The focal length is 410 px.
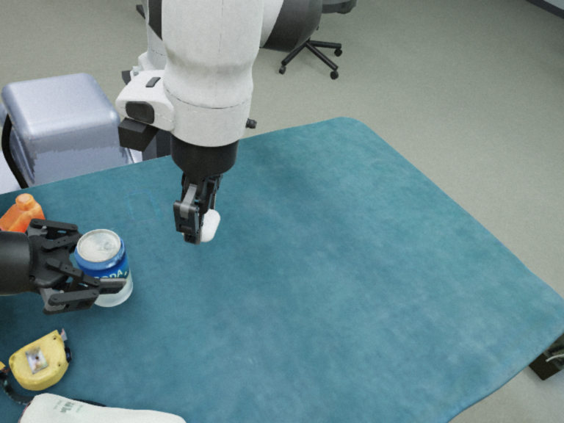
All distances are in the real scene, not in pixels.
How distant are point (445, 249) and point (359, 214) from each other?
191mm

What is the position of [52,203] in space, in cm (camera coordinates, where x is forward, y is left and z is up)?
(75.7, 42.1, 1.6)

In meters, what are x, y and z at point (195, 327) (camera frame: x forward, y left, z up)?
(0.643, 0.135, -0.182)

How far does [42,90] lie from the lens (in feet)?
3.038

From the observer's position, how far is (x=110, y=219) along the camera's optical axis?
2.479ft

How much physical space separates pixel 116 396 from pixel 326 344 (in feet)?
1.038

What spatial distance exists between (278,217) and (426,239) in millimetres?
316

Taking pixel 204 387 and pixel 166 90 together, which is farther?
pixel 204 387

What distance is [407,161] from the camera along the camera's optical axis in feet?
3.434

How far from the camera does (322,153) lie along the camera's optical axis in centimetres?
100.7

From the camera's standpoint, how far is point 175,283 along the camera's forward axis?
2.265 feet

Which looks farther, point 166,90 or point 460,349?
point 460,349

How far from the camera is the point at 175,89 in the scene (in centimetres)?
38.0

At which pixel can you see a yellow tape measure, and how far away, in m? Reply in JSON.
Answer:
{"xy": [25, 364], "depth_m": 0.534}

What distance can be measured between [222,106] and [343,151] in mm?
677

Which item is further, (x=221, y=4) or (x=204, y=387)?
(x=204, y=387)

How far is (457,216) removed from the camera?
0.939m

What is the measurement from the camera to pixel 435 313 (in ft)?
2.445
